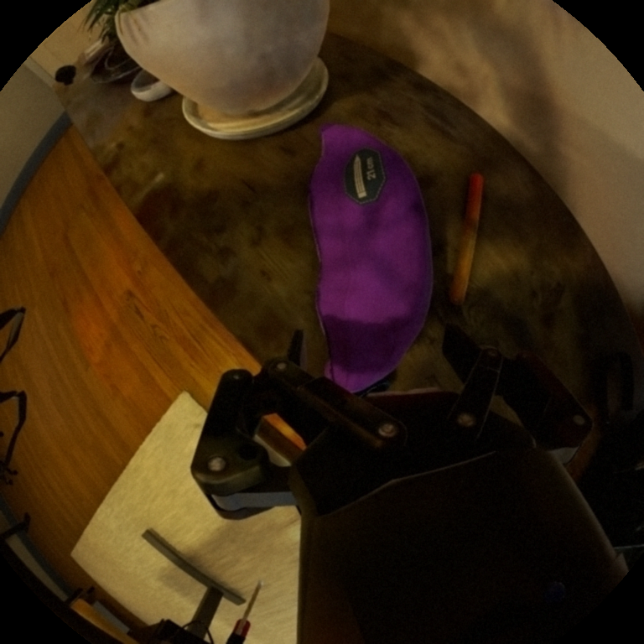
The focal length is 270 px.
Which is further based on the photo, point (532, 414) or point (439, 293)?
point (439, 293)

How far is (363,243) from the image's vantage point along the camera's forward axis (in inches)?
6.31

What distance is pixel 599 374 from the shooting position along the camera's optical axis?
0.188 metres

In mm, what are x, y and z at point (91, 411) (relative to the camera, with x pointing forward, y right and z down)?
(1006, -1194, 463)

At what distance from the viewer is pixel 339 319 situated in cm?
17.1

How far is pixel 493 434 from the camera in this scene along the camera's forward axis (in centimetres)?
7.1

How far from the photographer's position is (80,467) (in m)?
1.000

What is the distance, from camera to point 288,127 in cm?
21.7

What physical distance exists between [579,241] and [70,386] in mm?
1913

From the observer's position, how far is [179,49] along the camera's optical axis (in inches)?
3.72

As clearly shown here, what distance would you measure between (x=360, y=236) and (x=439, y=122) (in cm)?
18.8

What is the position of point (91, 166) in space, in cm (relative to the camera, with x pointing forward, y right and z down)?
(107.0, -143.8, -97.2)

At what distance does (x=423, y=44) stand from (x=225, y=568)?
6.129 ft

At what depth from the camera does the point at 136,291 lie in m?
1.015

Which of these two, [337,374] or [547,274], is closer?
[337,374]

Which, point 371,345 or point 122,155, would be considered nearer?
point 371,345

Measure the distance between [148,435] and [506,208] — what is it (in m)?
1.374

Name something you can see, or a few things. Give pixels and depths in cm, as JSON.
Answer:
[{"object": "red-orange marker", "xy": [471, 234], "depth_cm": 19.5}]
